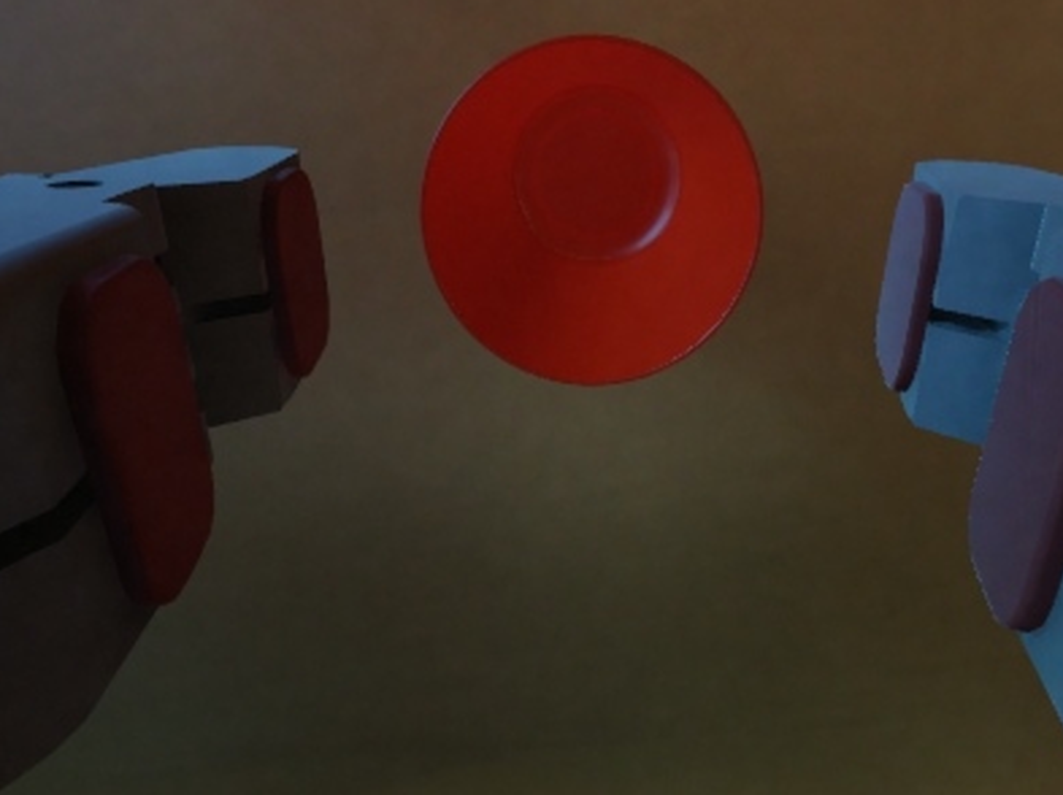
Prompt: What would you say the width of the red plastic cup is?
(A) 80 millimeters (B) 45 millimeters
Response: (A) 80 millimeters

Prompt: Quick one: depth of the red plastic cup?
(A) 132 millimeters (B) 256 millimeters (C) 498 millimeters
Response: (B) 256 millimeters

